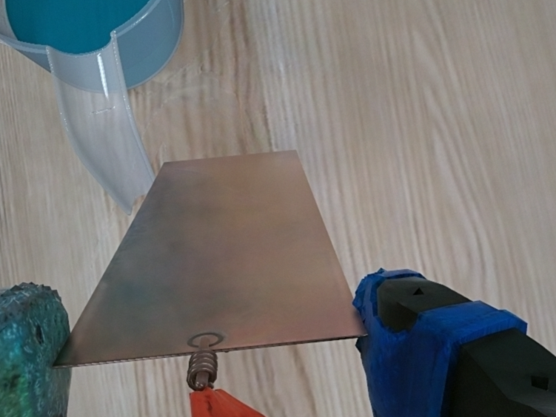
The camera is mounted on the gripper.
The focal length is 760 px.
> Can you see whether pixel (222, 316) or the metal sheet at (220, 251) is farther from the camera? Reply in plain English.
That's the metal sheet at (220, 251).
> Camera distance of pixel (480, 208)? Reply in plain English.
Maybe 14.0 inches.
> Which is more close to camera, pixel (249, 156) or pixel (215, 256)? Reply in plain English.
Going with pixel (215, 256).
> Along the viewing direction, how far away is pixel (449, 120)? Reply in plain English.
14.3 inches.
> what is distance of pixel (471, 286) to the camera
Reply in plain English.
Its depth is about 13.8 inches.
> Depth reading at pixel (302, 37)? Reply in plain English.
I'd estimate 14.6 inches.
